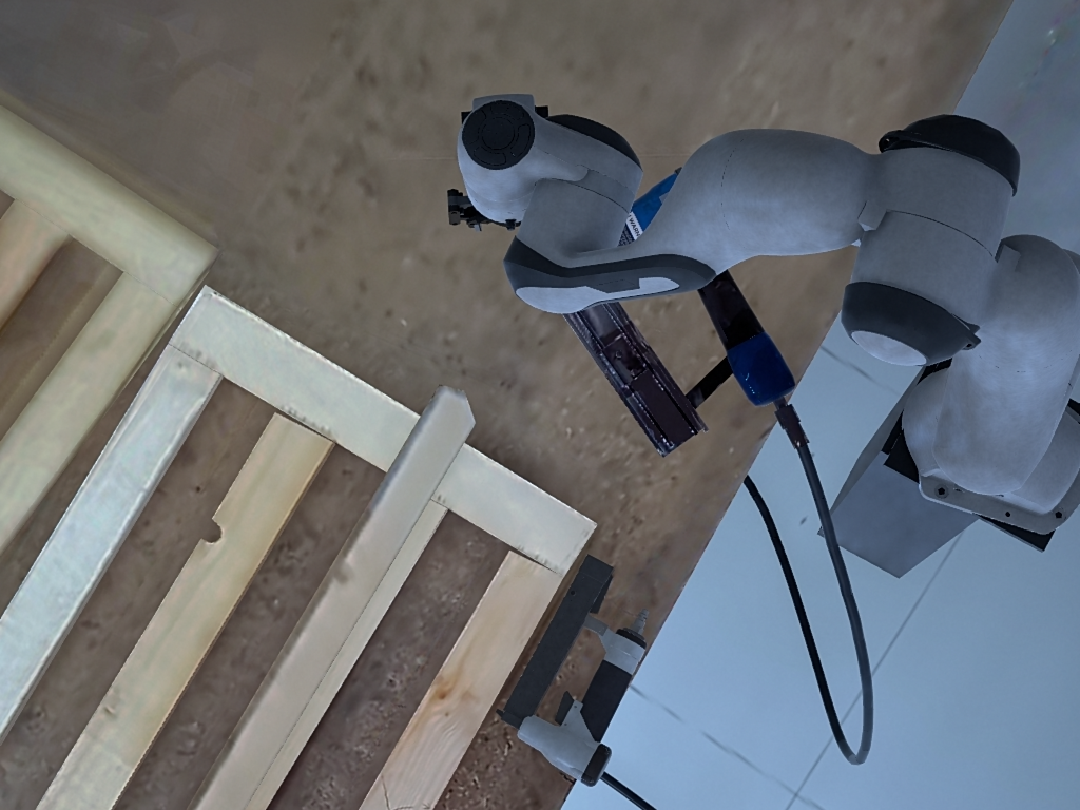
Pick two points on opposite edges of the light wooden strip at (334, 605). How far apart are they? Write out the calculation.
True size ≈ 5.8 cm
Edge pixels: (314, 593), (358, 620)
Apparent size = √((358 − 314)² + (620 − 593)²) = 52 px
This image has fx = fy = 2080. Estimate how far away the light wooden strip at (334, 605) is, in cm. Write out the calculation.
Depth = focal length × true size / apparent size = 2080 × 5.8 / 52 = 232.0 cm
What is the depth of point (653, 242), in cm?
185.7
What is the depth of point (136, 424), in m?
2.394
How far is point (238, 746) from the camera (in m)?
2.312
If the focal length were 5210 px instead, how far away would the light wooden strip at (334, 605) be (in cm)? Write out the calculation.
Depth = focal length × true size / apparent size = 5210 × 5.8 / 52 = 581.1 cm
